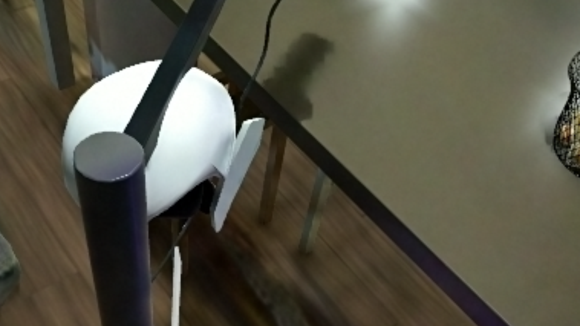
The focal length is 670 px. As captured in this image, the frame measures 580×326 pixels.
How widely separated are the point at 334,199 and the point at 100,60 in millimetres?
833

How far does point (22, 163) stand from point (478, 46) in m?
1.397

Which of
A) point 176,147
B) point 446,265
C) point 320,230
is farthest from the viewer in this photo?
point 320,230

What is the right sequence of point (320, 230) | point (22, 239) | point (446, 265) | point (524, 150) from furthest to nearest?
1. point (320, 230)
2. point (22, 239)
3. point (524, 150)
4. point (446, 265)

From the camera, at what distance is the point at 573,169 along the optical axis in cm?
88.4

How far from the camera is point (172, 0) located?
1.014 meters

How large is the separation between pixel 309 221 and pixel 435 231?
37.97 inches

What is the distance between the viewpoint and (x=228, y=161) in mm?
437

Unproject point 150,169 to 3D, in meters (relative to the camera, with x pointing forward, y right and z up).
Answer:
(0.388, -0.081, -0.004)

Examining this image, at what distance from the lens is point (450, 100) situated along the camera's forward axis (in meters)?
0.943

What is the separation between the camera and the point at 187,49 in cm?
42.1

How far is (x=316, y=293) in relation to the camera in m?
1.765

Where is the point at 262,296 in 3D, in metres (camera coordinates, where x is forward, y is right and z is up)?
(1.737, -0.072, -0.350)

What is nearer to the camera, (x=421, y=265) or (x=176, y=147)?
(x=176, y=147)

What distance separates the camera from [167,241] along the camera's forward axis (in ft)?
5.944

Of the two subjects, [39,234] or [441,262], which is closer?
[441,262]

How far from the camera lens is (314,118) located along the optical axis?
0.881 meters

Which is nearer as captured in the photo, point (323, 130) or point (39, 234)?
point (323, 130)

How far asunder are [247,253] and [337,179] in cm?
100.4

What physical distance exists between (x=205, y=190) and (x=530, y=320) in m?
0.422

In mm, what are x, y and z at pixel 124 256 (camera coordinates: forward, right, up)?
(368, -92, -52)

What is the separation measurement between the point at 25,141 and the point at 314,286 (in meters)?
0.962

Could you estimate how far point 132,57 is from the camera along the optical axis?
1838 millimetres
